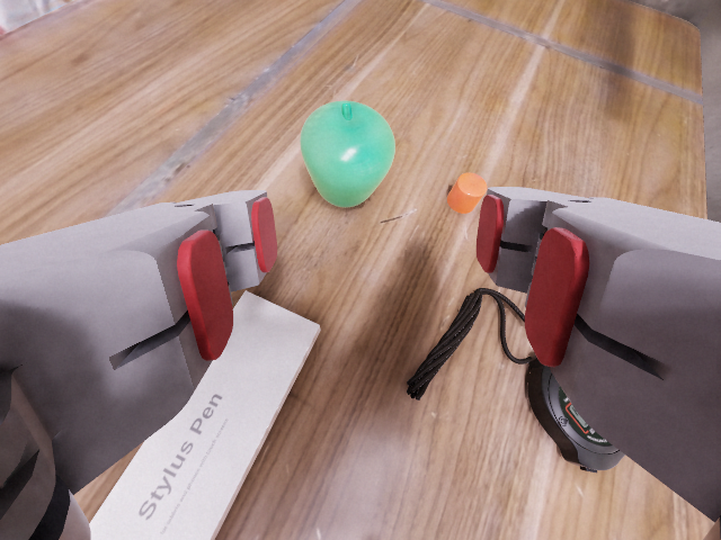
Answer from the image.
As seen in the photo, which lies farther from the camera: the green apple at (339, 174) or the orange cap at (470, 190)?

the orange cap

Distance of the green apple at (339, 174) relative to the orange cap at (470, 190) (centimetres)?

11.8 centimetres

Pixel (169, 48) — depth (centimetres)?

32.2 centimetres

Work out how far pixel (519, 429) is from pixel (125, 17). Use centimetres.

57.7 centimetres

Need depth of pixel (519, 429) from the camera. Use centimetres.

19.3 centimetres

